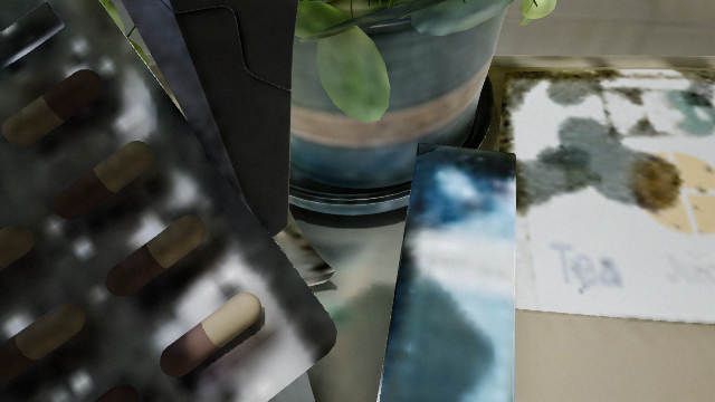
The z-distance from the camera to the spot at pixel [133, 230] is 83 mm.
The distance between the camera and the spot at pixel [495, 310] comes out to 163 mm.
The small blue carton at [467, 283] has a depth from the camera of 169 mm.
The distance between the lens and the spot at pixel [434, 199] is 191 mm.
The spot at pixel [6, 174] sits 84 mm from the camera.
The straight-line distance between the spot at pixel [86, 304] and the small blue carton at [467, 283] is 124 mm.
